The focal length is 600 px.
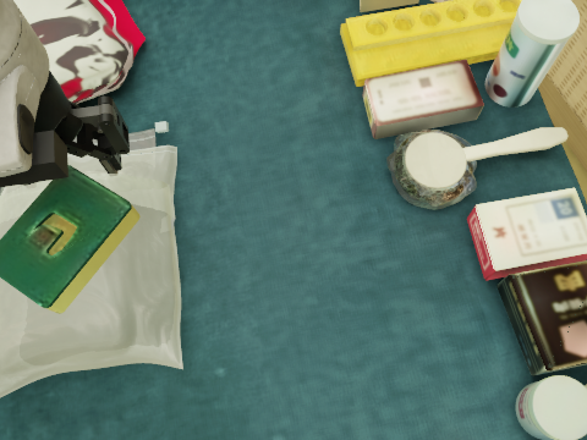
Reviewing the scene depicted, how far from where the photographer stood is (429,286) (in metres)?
0.589

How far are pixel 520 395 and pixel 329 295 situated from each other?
19.9 cm

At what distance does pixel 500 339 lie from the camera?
0.569 m

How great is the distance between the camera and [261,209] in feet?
2.044

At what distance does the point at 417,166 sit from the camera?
1.969 ft

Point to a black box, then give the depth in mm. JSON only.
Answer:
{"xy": [538, 311], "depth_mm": 532}

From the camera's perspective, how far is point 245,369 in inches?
22.29

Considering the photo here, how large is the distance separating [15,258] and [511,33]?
50.1 cm

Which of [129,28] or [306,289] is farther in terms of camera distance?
[129,28]

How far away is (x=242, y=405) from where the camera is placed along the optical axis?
21.85 inches

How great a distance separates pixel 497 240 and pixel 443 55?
229 mm

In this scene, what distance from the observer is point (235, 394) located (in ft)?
1.833

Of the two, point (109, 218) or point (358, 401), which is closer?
point (109, 218)

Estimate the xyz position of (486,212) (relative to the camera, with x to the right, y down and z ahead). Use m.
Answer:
(0.188, -0.008, 0.576)

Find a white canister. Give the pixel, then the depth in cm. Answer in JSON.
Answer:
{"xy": [515, 55], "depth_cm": 58.6}

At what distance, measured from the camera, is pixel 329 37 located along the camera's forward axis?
697 millimetres

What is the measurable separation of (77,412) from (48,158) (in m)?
0.263

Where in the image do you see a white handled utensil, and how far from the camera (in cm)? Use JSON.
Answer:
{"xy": [431, 158], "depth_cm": 60.3}

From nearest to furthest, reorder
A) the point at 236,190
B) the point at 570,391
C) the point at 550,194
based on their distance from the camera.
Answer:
the point at 570,391, the point at 550,194, the point at 236,190

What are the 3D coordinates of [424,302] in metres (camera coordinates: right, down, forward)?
(0.130, 0.081, 0.584)
